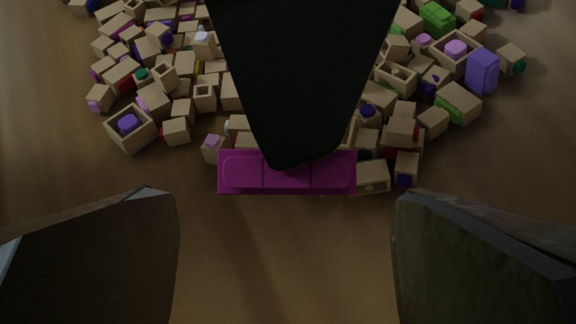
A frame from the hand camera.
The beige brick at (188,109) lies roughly 0.16 m from the fingertips.
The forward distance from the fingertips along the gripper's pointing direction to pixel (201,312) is 0.04 m.
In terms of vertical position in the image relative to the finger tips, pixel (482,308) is further down.
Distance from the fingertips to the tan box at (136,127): 0.17 m.
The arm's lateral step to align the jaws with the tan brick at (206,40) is 0.03 m left.
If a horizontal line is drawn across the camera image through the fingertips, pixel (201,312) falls below it.
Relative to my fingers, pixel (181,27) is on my left.
